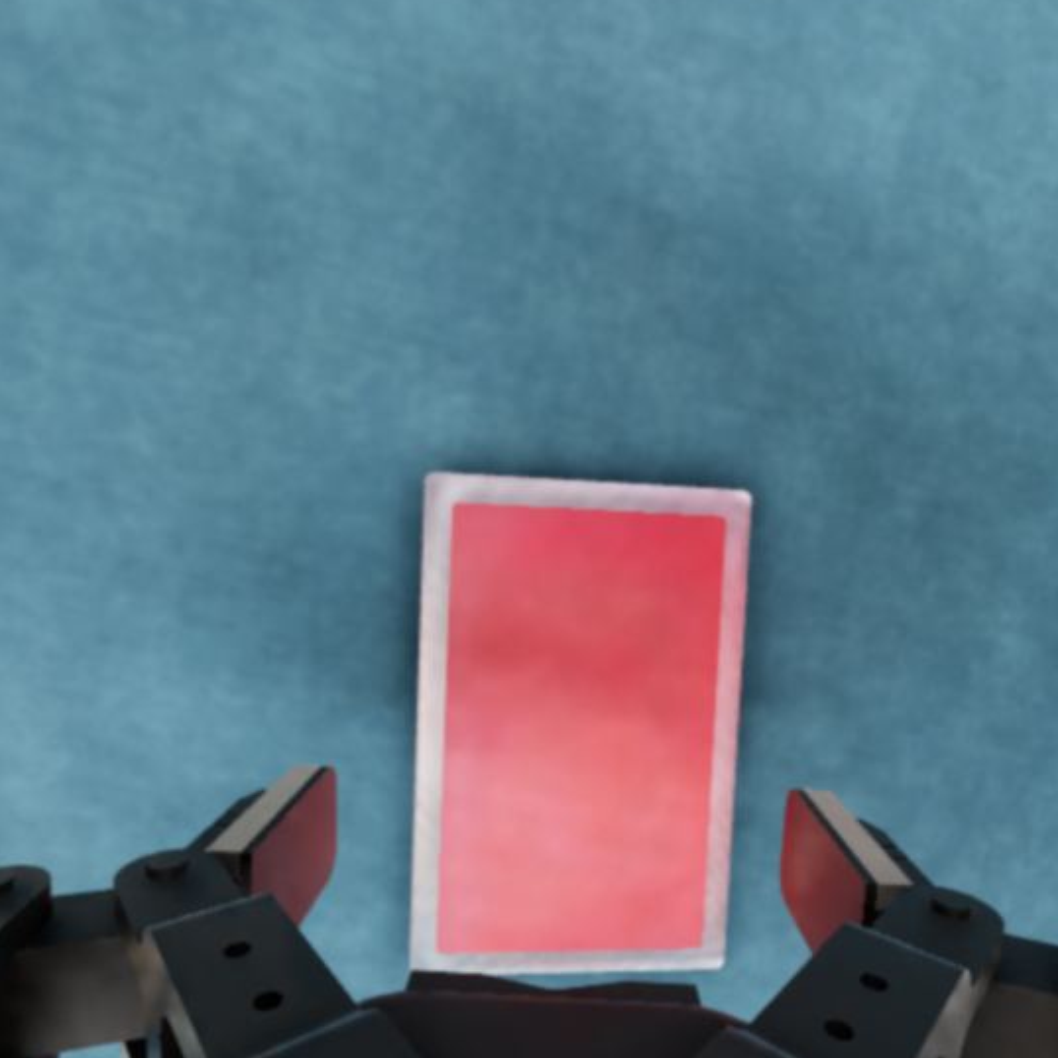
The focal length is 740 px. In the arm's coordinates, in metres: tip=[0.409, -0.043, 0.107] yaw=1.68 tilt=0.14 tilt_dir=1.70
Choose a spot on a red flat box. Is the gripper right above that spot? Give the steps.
Red flat box: at (590, 675)
Where the gripper would land: (540, 748)
Gap right in the image ~ 0.012 m
Gap up in the image ~ 0.019 m
Image right, in the arm's axes = (cos(yaw), sin(yaw)) = (cos(1.68), sin(1.68)) = (-0.109, 0.994)
Image up, in the arm's axes = (-sin(yaw), cos(yaw)) = (-0.994, -0.109)
Move = gap right * image right + gap up * image up = 0.012 * (-0.109, 0.994) + 0.019 * (-0.994, -0.109) = (-0.020, 0.010) m
Goal = tip + move = (0.409, -0.043) + (-0.020, 0.010) = (0.389, -0.033) m
Length of the move = sqrt((-0.020)**2 + 0.010**2) = 0.022 m
Lined up (within 0.02 m)? 0.022 >= 0.02, so no
